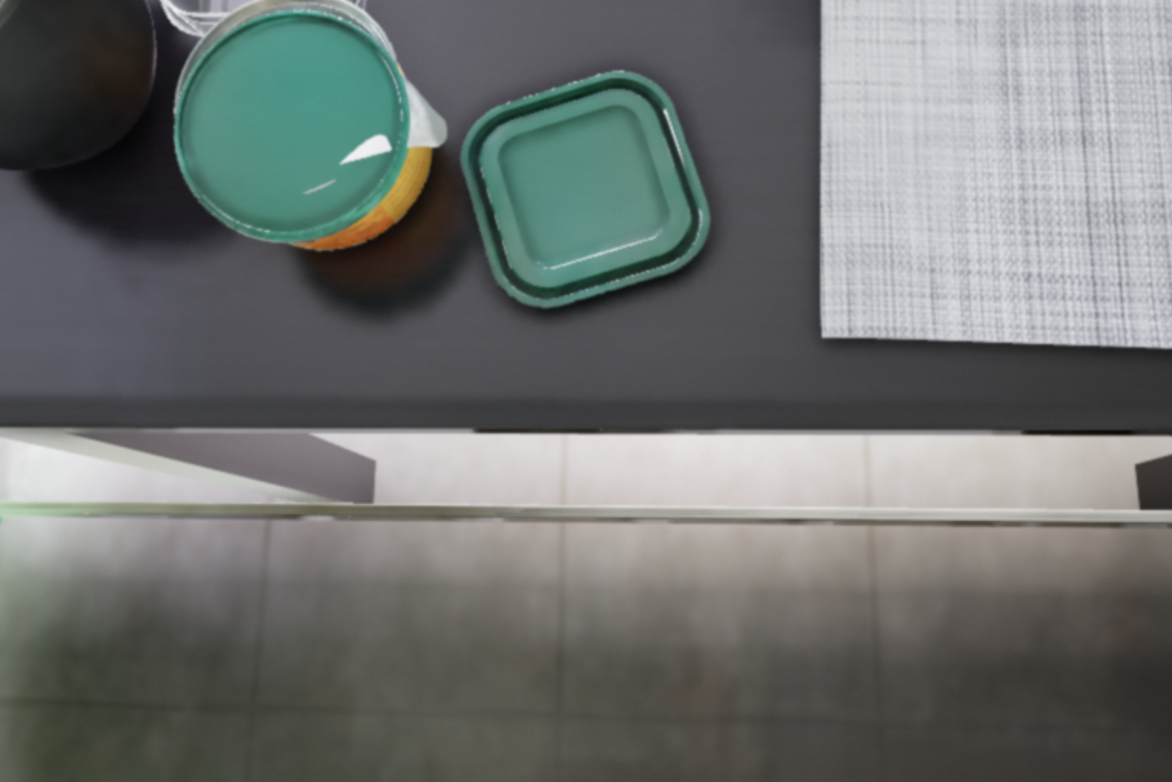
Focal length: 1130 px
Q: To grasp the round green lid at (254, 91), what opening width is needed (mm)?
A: 88
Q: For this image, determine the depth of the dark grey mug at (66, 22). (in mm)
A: 405
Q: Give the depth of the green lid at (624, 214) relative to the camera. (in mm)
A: 456
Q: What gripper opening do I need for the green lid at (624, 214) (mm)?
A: 91
